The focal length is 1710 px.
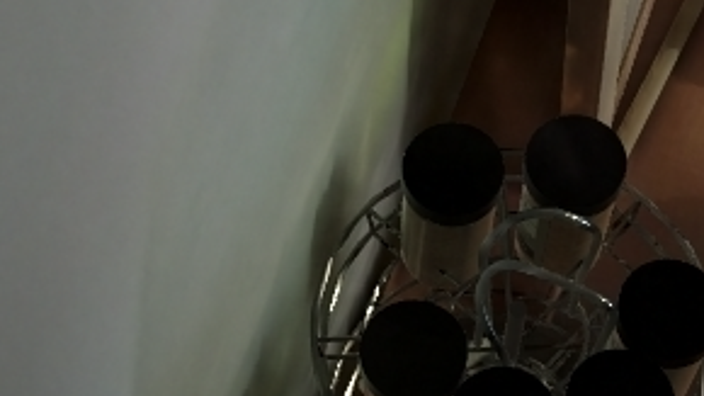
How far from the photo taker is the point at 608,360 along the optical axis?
67.8 centimetres

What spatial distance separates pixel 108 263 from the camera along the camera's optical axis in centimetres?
44.4

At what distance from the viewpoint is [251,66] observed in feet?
1.724

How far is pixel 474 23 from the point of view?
1088 millimetres

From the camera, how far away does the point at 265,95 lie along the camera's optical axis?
0.559 meters

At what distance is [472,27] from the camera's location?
1083 millimetres

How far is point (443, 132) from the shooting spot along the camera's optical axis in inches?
28.48

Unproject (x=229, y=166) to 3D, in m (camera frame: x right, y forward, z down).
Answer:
(-0.039, 0.542, -0.010)

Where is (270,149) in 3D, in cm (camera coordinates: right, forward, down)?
(-2.8, 59.5, -1.7)

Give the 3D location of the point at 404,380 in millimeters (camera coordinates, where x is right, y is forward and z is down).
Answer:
(21, 676, 72)

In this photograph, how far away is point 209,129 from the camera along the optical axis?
0.501 metres

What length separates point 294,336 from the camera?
78.5cm
